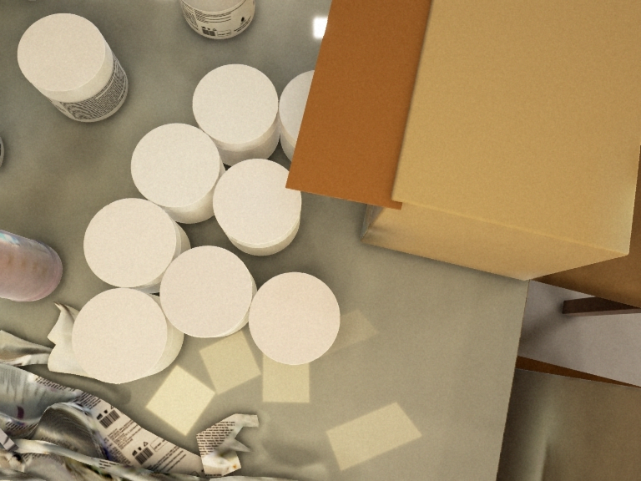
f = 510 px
What distance is the label seen at (215, 442) from the camera at (metres)?
0.604 m
Does the point at (37, 275) or the labelled jar seen at (232, 22) sit farther from the camera?
the labelled jar seen at (232, 22)
depth of the point at (371, 58)
[metres]
0.498 m
the depth at the point at (603, 324) (metres)?
1.437 m
does the point at (235, 10) sit closer to the lens than the point at (115, 202) does
no
Looking at this photo, what's the depth of the point at (569, 230) (metres)?
0.466 m
How far off is the point at (637, 379) from whoever took this picture (metres)?
1.415 m
